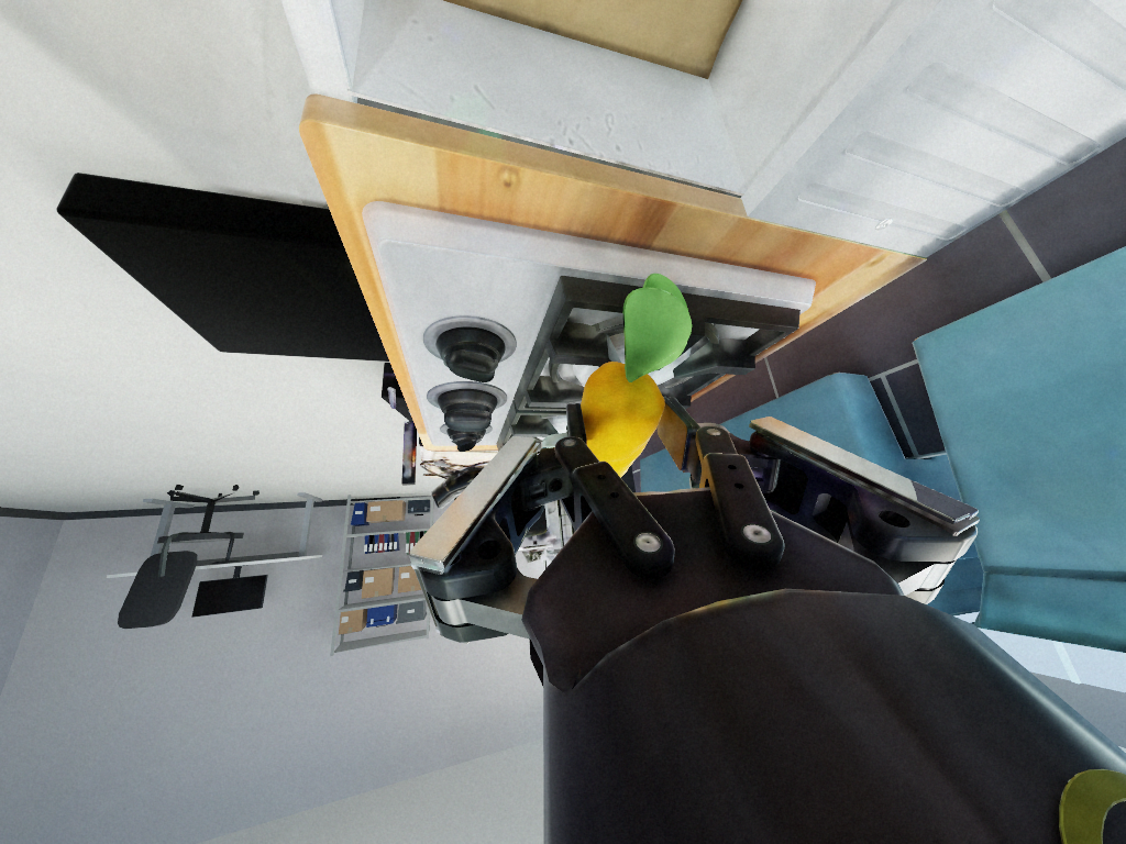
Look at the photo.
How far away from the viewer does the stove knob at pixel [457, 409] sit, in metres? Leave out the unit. 0.241
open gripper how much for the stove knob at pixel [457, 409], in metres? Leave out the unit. 0.039
